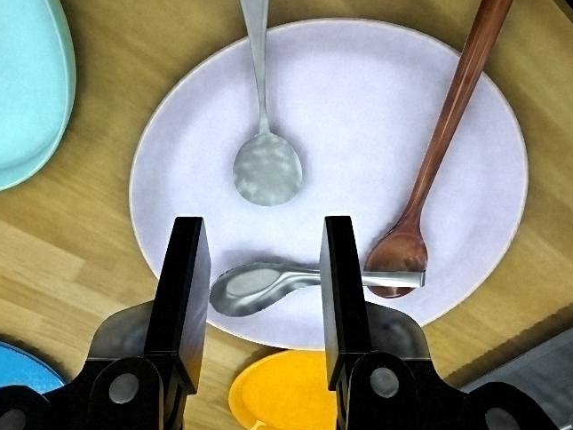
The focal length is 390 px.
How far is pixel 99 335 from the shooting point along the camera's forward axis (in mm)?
79

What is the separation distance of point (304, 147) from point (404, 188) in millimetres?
72

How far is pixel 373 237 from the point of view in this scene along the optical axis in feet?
0.90

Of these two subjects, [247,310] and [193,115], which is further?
[247,310]

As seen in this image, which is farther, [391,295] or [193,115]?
[391,295]

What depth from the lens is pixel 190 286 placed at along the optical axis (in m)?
0.08

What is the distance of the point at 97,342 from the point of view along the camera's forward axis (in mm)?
78

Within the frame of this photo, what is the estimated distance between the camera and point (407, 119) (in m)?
0.23

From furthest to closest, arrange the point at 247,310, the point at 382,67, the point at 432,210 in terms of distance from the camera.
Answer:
the point at 247,310 → the point at 432,210 → the point at 382,67

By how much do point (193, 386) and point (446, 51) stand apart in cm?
18.4

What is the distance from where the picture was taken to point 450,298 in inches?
11.36

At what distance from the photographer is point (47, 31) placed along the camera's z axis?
19.7 centimetres

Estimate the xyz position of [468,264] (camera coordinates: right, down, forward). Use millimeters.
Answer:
(130, 35, 279)

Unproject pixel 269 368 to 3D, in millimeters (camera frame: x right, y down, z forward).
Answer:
(-16, 144, 363)

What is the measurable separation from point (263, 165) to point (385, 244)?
0.10 meters

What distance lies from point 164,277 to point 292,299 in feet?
0.77

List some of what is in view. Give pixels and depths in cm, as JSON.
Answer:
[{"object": "wooden spoon", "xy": [401, 247], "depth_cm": 27.6}, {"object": "silver spoon", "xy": [271, 156], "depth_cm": 23.5}]

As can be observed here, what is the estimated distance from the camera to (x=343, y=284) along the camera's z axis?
0.282 feet
